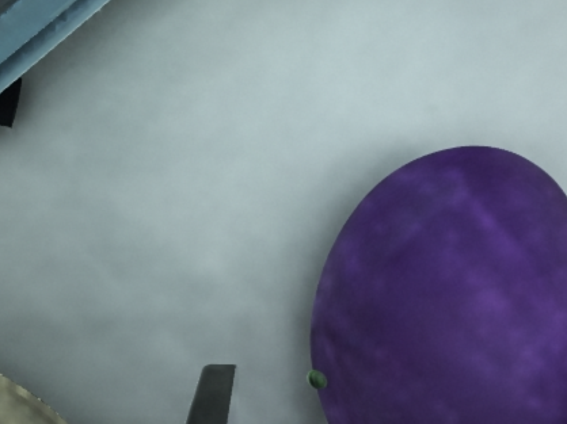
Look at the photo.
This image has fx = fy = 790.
sideways alignment to point (308, 190):
left: 1.1 in
closer object to fingertips point (120, 106) vs point (273, 366):
point (273, 366)
remaining stroke from the jaw tips to point (308, 190):
2.5 in
